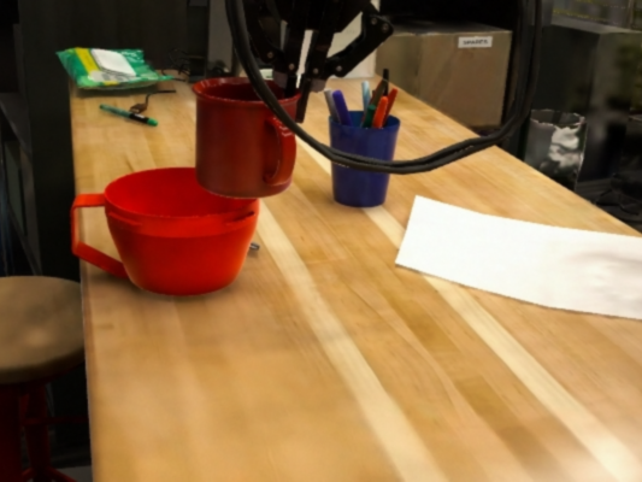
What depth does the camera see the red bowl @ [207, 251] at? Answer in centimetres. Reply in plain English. Somewhere near 70.5 cm.
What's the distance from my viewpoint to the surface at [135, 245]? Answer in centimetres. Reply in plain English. 70.4 cm from the camera.
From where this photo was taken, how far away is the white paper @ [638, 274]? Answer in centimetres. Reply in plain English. About 82.7 cm.
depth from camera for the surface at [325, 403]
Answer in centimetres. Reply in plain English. I'd say 59.3 cm.
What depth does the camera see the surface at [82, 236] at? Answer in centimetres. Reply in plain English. About 85.1 cm.
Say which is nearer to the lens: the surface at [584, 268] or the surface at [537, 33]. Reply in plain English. The nearer one is the surface at [537, 33].
